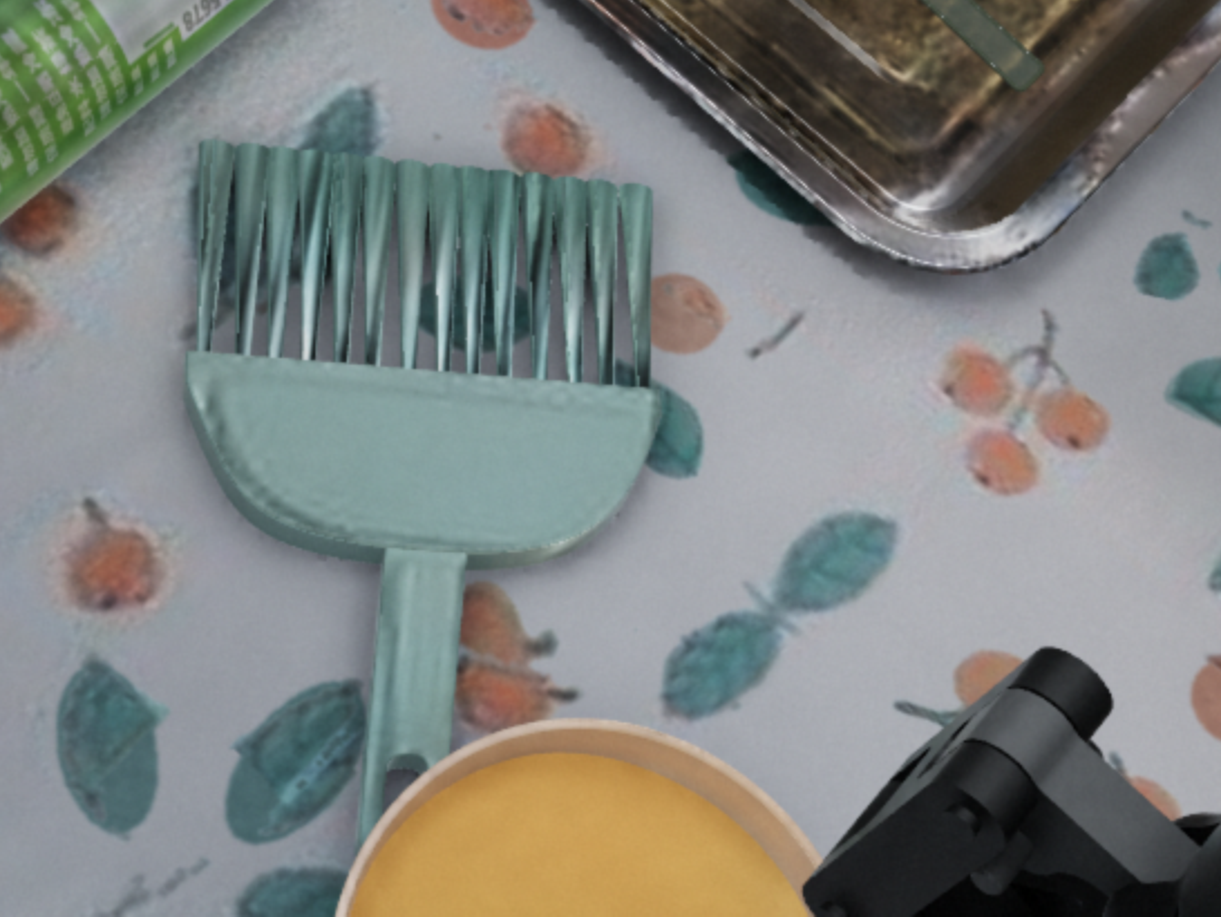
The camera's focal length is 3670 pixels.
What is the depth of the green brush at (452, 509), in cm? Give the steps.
Physical span ≈ 9.4 cm
Edges: (224, 493), (610, 521)
Span in pixels = √((610 - 224)² + (521 - 493)²) = 387 px
Depth = focal length · physical span / span in pixels = 3670 · 9.4 / 387 = 89.1 cm
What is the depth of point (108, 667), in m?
0.87
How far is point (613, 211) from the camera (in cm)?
95.6
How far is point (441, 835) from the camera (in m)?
0.82
